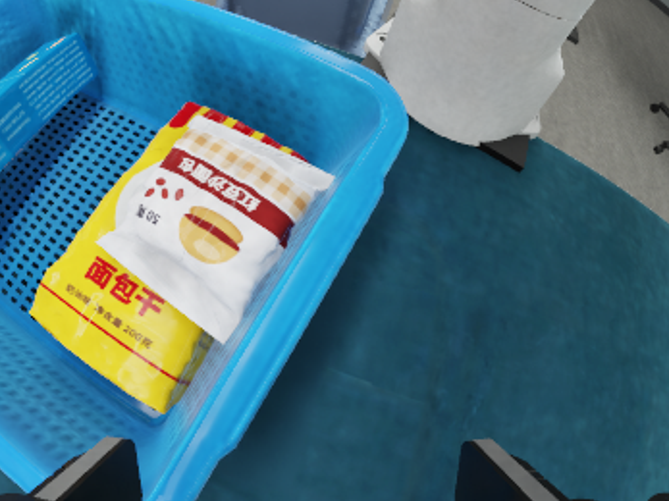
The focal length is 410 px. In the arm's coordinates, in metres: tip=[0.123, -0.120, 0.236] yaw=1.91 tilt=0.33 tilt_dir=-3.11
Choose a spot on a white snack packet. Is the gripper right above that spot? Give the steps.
White snack packet: at (236, 228)
Where the gripper would land: (277, 431)
Offset right in the picture ≈ -0.024 m
Offset up in the picture ≈ 0.095 m
Picture right, in the arm's axes = (cos(yaw), sin(yaw)) = (cos(1.91), sin(1.91)) = (-0.333, 0.943)
Picture up, in the arm's axes = (-sin(yaw), cos(yaw)) = (-0.943, -0.333)
Move = offset right · picture right + offset up · picture up = -0.024 · (-0.333, 0.943) + 0.095 · (-0.943, -0.333) = (-0.082, -0.054) m
Goal = tip + move = (0.123, -0.120) + (-0.082, -0.054) = (0.041, -0.174) m
Length of the move = √((-0.082)² + (-0.054)²) = 0.098 m
Lined up (within 0.02 m)? 0.098 ≥ 0.02, so no
